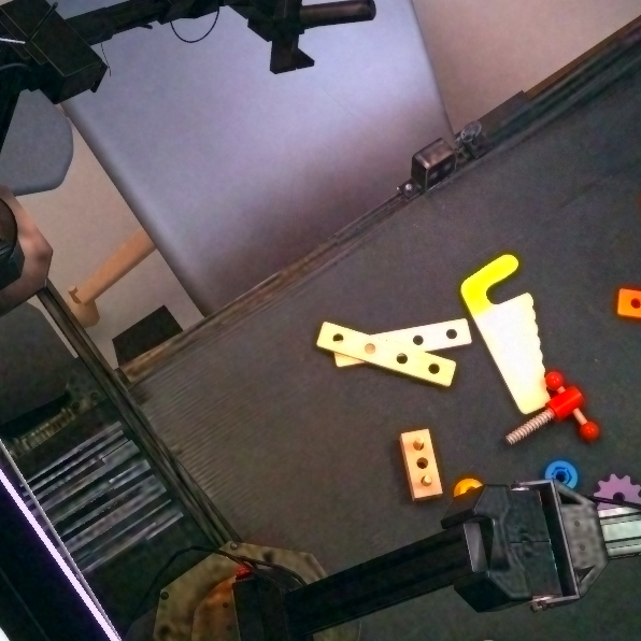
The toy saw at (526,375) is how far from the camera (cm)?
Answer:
176 centimetres.
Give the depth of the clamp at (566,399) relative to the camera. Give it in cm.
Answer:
173 centimetres.
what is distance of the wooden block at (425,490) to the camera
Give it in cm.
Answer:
170 centimetres.
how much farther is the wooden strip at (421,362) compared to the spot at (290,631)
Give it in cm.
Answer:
30 centimetres.
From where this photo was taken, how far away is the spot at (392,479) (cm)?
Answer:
172 centimetres.
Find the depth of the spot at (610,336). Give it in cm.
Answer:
178 centimetres.
